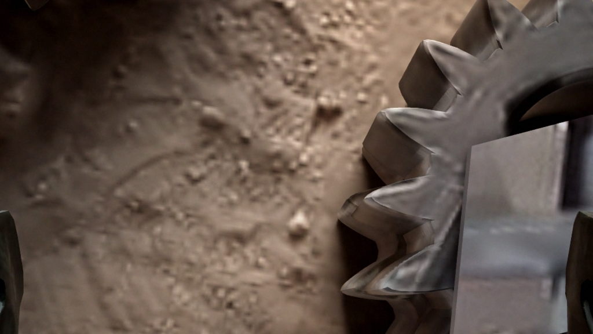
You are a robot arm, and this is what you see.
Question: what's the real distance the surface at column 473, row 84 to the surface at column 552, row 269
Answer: ~6.5 centimetres.

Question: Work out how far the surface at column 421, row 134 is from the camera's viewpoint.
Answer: ~23.2 centimetres.

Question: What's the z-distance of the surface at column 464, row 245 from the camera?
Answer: ~22.0 centimetres.

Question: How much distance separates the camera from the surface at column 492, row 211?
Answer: ~22.3 centimetres.

